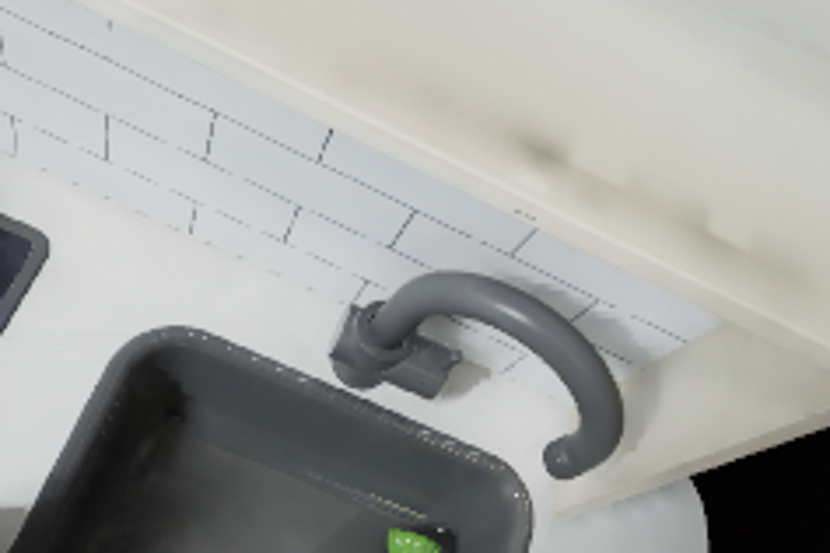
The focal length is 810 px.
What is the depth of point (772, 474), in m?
1.217
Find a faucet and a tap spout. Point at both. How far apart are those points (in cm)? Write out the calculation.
Faucet: pixel (415, 358), depth ≈ 42.0 cm
Tap spout: pixel (579, 355), depth ≈ 33.0 cm
Gap in the image plane ≈ 6.3 cm
Depth gap = 42.0 - 33.0 = 9.0 cm
Straight-line distance = √(gap in the image plane² + depth gap²) = √(6.3² + 9.0²) = 11.0 cm
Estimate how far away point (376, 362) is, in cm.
41.0
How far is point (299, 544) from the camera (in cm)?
47.0
